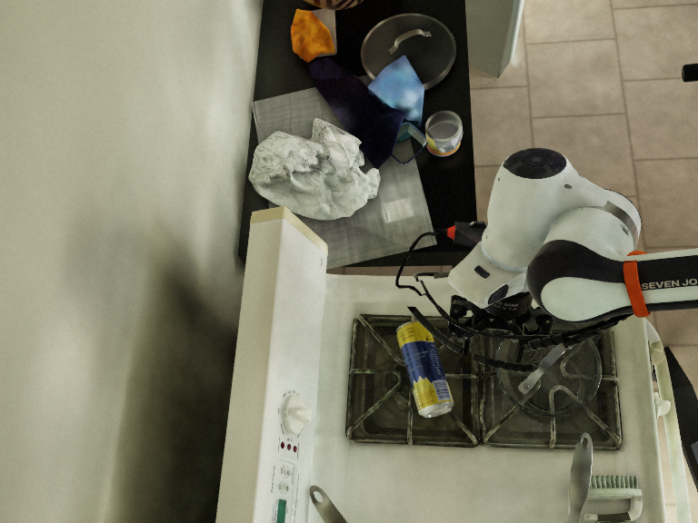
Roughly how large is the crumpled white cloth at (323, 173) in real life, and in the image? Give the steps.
Real size ≈ 28.9 cm
Edge pixels: (260, 142), (373, 198)
Size in pixels = sqrt((373 - 260)^2 + (198 - 142)^2) = 126 px
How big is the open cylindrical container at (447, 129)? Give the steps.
Real size ≈ 9.5 cm
Edge pixels: (444, 110), (444, 155)
Size in pixels = 155 - 110 = 45 px
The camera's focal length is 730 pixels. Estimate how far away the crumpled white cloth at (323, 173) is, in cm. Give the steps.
Distance = focal length * real size / size in pixels = 730 * 28.9 / 126 = 167.4 cm
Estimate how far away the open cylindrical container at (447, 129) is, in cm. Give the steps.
Distance = focal length * real size / size in pixels = 730 * 9.5 / 45 = 154.1 cm
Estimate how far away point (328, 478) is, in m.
1.19
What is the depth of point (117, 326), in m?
1.01
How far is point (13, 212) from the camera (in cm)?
77.4
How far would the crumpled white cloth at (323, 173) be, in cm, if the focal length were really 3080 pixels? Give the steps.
Distance = focal length * real size / size in pixels = 3080 * 28.9 / 126 = 706.4 cm
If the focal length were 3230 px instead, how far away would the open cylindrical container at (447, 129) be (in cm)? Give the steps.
Distance = focal length * real size / size in pixels = 3230 * 9.5 / 45 = 681.9 cm
